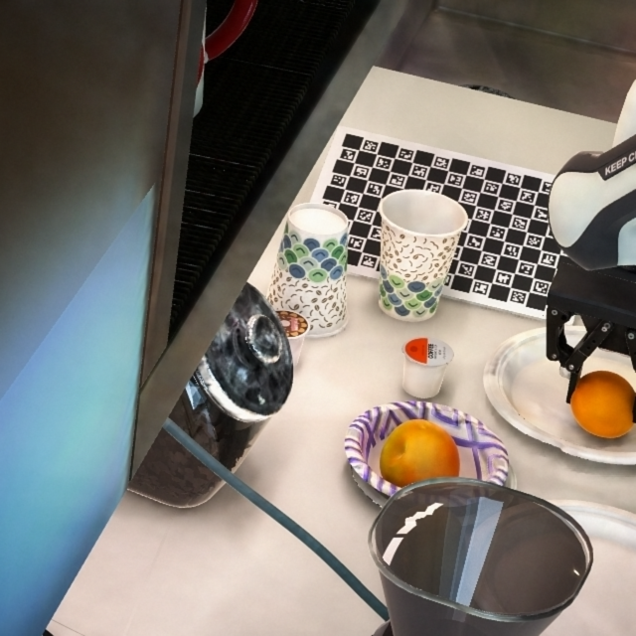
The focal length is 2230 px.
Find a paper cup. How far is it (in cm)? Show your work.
Position in the image: (418, 272)
Opposite edges: (423, 190), (423, 319)
Apparent span = 319 − 190 = 129 px
True span ≈ 13.1 cm
Distance from the camera = focal length × true span / apparent span = 2230 × 13.1 / 129 = 226.5 cm
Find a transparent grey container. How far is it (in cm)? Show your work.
Position in the image: (430, 543)
Opposite edges: (378, 513), (584, 582)
Apparent span = √((584 − 378)² + (582 − 513)²) = 217 px
True span ≈ 13.9 cm
Distance from the camera = focal length × true span / apparent span = 2230 × 13.9 / 217 = 142.8 cm
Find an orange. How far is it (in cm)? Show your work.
Position in the image: (600, 404)
Opposite edges: (601, 437), (604, 370)
Apparent span = √((604 − 601)² + (437 − 370)²) = 67 px
True span ≈ 6.3 cm
Distance from the camera = focal length × true span / apparent span = 2230 × 6.3 / 67 = 209.7 cm
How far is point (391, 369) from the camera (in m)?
2.18
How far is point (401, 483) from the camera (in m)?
1.97
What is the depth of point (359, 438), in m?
2.02
